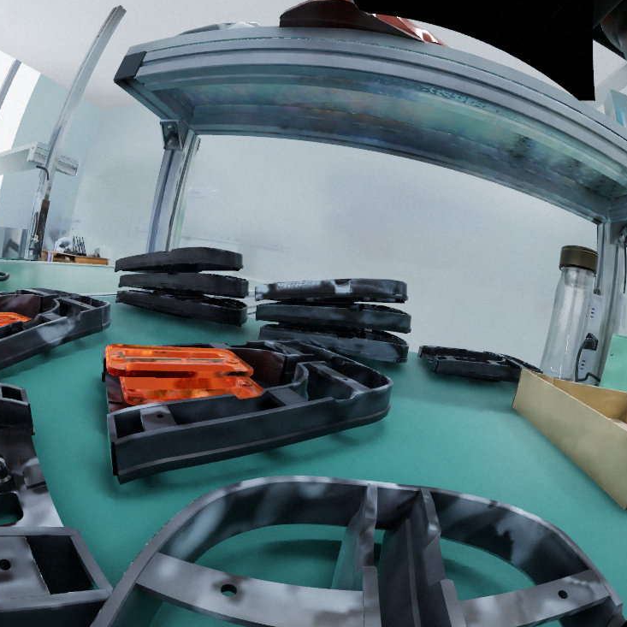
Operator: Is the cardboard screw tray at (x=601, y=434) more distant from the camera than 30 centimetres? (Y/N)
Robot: N
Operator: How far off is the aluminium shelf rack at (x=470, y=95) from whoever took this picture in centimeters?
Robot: 22.7 centimetres
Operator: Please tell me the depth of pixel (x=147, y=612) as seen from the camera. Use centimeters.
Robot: 3.2 centimetres
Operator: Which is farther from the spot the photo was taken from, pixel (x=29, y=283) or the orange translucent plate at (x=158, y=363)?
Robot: pixel (x=29, y=283)
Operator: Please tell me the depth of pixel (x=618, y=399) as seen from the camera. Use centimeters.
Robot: 20.8 centimetres
